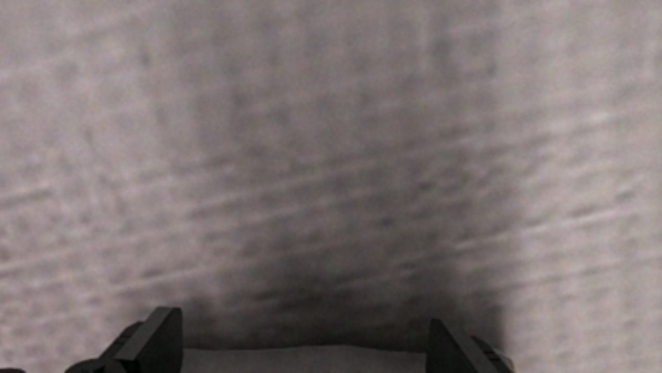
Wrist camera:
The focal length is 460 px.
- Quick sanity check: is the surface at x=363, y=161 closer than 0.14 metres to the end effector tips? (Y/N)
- Y
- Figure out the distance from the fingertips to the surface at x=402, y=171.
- approx. 2.4 inches
